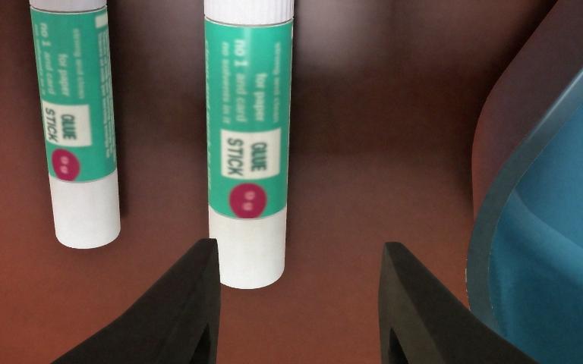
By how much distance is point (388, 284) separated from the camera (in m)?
0.11

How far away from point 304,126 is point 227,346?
86 millimetres

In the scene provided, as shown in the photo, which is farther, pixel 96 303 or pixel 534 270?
pixel 96 303

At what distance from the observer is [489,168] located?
0.15 m

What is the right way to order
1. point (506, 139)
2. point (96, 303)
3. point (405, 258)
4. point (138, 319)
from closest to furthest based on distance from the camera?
point (138, 319) < point (405, 258) < point (506, 139) < point (96, 303)

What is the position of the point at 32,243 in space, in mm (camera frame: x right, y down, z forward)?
(-84, 20, 218)

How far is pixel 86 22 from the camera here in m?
0.17

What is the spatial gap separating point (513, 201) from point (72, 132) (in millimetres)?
129

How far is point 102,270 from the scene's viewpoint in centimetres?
22.2

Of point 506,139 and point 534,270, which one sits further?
point 534,270

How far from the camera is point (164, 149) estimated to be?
20.3cm

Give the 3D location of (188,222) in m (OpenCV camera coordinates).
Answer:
(-0.032, 0.013, 0.214)

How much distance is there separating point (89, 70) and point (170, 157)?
3.9 centimetres

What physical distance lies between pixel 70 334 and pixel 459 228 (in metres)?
0.14

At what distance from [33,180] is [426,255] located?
4.95 inches

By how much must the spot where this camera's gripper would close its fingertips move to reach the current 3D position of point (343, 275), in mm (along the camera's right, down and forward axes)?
(16, 16, 103)

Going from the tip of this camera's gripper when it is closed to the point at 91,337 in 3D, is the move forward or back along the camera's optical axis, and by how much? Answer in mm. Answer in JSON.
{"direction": "back", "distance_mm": 42}

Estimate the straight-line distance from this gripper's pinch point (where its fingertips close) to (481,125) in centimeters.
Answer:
8.6

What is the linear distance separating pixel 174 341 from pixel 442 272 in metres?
0.15

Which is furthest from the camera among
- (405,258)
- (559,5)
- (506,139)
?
(559,5)

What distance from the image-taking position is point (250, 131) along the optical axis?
0.576 feet

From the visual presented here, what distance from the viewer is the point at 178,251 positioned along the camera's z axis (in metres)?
0.22

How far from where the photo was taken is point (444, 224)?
21.3 cm

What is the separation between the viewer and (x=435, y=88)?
194mm

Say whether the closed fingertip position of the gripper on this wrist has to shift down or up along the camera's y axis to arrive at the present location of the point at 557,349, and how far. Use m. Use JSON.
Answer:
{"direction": "down", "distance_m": 0.028}

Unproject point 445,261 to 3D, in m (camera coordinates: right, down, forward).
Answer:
(0.050, 0.026, 0.219)

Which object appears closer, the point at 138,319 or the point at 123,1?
the point at 138,319
